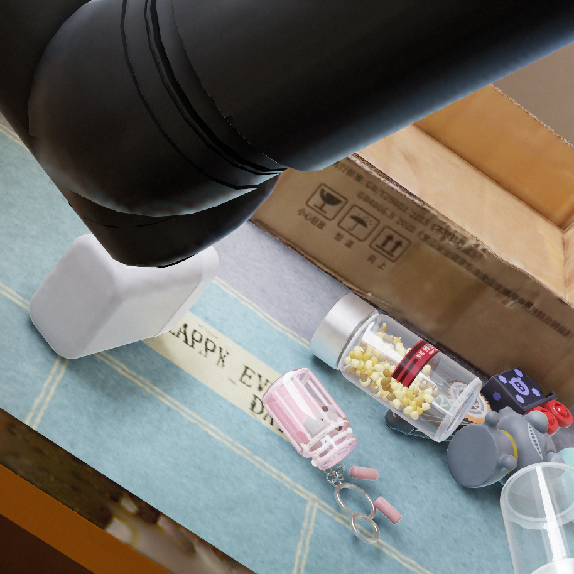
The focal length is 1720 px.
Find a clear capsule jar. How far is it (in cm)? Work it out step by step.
Pixel: (396, 363)
Edges: (353, 336), (465, 415)
Apparent span = sqrt((465 - 353)^2 + (415 - 336)^2) = 137 px
True span ≈ 8.0 cm
Depth = focal length * true span / apparent span = 1720 * 8.0 / 137 = 100.4 cm
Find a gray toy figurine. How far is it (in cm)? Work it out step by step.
Pixel: (512, 433)
Edges: (447, 465), (546, 430)
Apparent span = sqrt((546 - 447)^2 + (465 - 430)^2) = 105 px
True span ≈ 6.4 cm
Depth = focal length * true span / apparent span = 1720 * 6.4 / 105 = 104.8 cm
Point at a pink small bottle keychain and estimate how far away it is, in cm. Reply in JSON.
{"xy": [286, 397], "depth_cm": 91.0}
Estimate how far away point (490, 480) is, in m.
0.977
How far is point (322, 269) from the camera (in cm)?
106.7
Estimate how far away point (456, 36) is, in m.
0.466
